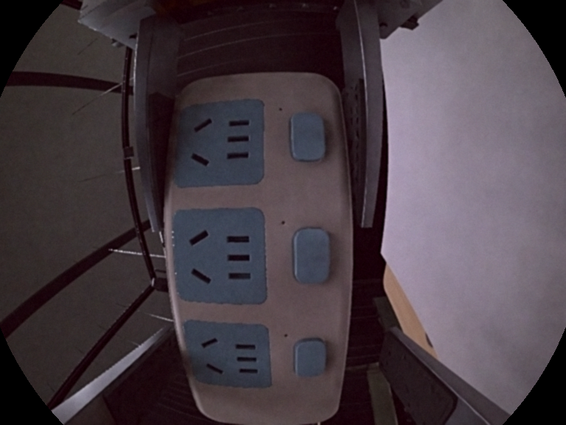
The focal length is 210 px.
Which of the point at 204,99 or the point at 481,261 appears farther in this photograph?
the point at 481,261

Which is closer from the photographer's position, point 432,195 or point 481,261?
point 481,261

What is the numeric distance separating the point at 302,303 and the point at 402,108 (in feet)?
1.22

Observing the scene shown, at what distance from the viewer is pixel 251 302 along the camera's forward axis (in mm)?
68

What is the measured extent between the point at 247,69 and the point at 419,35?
1.33 m

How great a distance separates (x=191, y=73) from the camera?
1202mm

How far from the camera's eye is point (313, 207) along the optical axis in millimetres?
70

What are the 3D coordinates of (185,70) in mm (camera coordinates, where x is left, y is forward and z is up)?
(749, 1236, 1088)

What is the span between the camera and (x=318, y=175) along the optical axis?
70mm

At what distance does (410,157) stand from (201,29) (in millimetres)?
1831

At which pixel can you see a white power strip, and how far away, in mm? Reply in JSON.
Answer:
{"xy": [266, 143], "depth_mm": 70}

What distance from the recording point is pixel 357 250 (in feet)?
4.92

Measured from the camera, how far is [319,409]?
0.07 metres

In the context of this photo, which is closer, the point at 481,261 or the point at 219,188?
the point at 219,188

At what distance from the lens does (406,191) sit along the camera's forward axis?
0.32m

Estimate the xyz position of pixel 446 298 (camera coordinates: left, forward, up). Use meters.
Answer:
(-0.201, 0.188, -0.105)

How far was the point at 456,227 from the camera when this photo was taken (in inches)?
7.20

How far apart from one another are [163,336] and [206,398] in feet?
0.12
